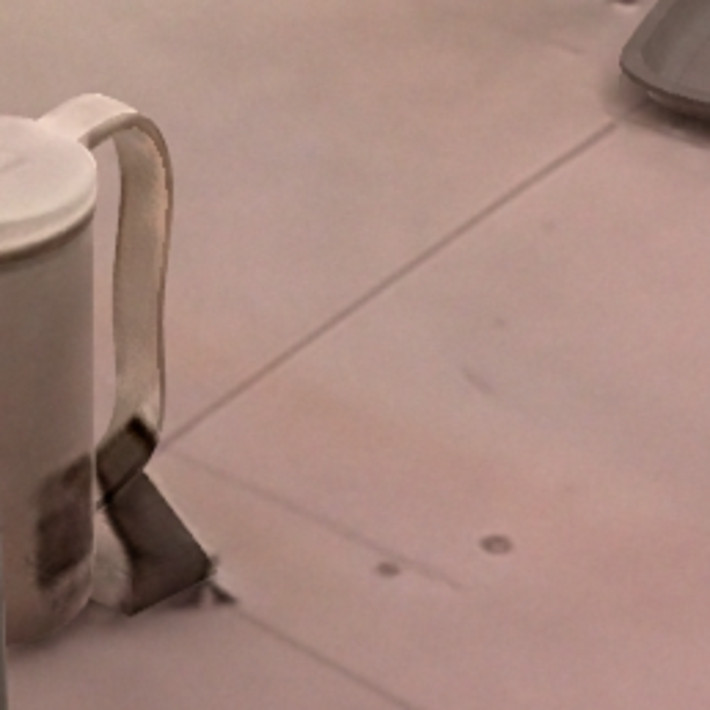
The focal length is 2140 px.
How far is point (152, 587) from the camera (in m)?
1.074
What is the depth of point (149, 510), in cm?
110.4
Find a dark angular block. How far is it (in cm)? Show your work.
Pixel: (158, 540)
Opposite edges: (93, 586), (181, 521)
Apparent span = √((181 − 93)² + (586 − 521)²) = 109 px
Physical span ≈ 5.8 cm
Depth = focal length × physical span ÷ apparent span = 2140 × 5.8 ÷ 109 = 113.9 cm
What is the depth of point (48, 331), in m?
0.951
